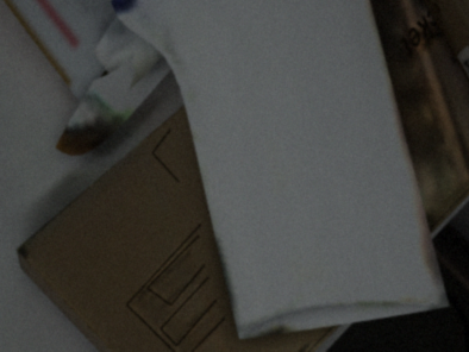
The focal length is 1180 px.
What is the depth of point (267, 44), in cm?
80.7
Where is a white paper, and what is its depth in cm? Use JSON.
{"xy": [271, 62], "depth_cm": 80.3}
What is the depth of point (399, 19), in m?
0.852
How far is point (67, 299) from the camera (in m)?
0.753
